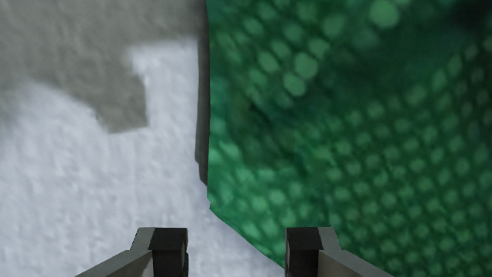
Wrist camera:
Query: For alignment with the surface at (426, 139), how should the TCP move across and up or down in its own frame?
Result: right 6.6 centimetres, then up 2.5 centimetres
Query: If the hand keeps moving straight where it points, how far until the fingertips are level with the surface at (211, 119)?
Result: 3.1 centimetres
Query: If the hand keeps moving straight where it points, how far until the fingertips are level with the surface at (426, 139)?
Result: 3.1 centimetres
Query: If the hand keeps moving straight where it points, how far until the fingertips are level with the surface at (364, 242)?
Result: 3.5 centimetres
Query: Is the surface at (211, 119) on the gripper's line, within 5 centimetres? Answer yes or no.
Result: yes
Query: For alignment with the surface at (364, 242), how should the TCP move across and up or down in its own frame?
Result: right 4.8 centimetres, then down 1.7 centimetres
